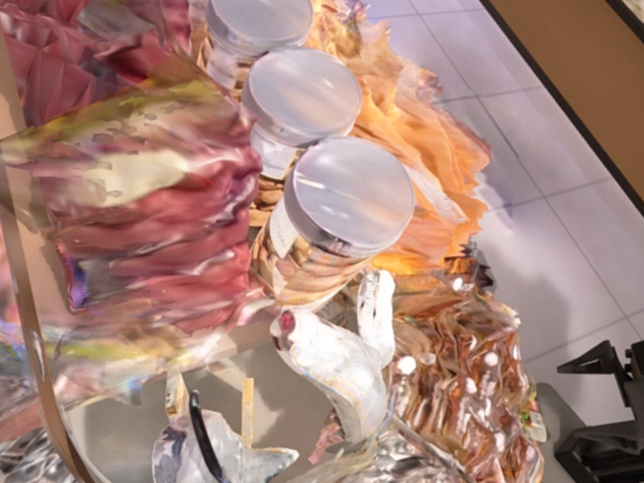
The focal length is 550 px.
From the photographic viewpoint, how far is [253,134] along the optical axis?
0.45 m

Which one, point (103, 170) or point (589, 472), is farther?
point (589, 472)

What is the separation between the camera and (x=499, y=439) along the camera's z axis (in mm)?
573

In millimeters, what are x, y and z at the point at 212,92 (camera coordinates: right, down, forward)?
(-64, -87, 316)

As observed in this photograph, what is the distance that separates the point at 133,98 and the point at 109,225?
0.269 ft

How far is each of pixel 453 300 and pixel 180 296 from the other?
1.055ft

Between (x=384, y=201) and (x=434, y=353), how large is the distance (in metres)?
0.23

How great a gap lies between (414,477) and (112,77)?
457mm

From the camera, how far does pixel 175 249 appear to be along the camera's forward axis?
371 millimetres

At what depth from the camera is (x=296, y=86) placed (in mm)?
450

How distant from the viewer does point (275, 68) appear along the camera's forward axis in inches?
17.83

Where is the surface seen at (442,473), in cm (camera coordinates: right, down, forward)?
(10.7, 20.6, 50.2)

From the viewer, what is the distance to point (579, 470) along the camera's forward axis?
163.8 centimetres

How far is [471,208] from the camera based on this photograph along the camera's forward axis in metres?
0.61

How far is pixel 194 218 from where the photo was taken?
0.35 m

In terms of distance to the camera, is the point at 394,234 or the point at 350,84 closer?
the point at 394,234

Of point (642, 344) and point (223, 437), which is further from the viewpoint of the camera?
point (642, 344)

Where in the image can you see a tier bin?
[6, 430]
